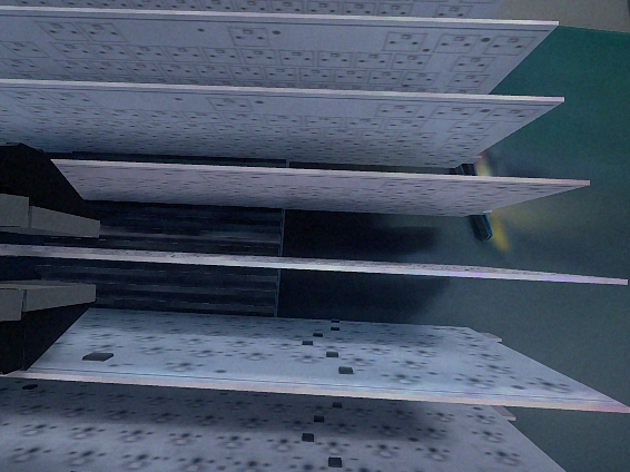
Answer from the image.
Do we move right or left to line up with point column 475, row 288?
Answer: The lateral correction needed for point column 475, row 288 is to the right.
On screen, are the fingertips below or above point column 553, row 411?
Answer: The fingertips appear above point column 553, row 411 in the photo.
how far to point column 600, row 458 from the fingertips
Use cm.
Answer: The straight-line distance between the gripper tips and point column 600, row 458 is 28.5 cm.
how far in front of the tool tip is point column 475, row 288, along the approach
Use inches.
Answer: Moving straight along its axis, the tool tip reaches the level of point column 475, row 288 after 5.0 in.
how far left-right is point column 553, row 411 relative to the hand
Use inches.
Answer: The left/right displacement of point column 553, row 411 relative to the tool tip is 8.9 in right.
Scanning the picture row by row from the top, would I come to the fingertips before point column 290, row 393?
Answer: Yes.
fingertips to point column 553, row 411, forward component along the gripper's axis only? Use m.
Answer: The fingertips would come level with point column 553, row 411 after a forward move of 0.102 m.
